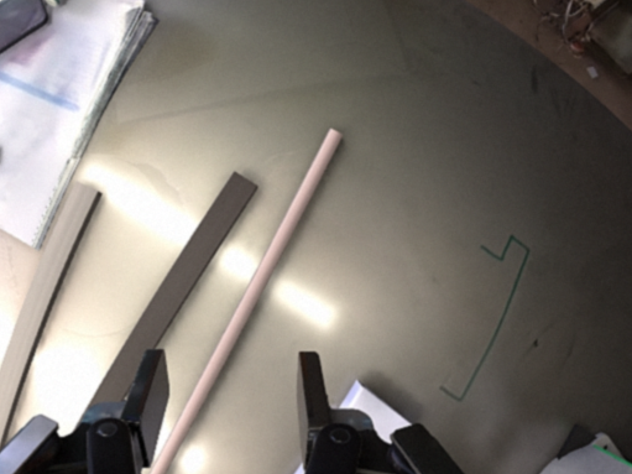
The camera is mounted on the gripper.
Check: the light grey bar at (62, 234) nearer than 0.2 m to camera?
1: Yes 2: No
2
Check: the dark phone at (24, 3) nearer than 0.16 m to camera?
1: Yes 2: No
2
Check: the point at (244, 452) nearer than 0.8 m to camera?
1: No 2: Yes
2
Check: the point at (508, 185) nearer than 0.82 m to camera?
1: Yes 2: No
1
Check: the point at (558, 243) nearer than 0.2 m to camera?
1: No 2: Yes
1
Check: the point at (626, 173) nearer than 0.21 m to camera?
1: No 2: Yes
1
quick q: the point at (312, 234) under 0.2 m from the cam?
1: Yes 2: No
2
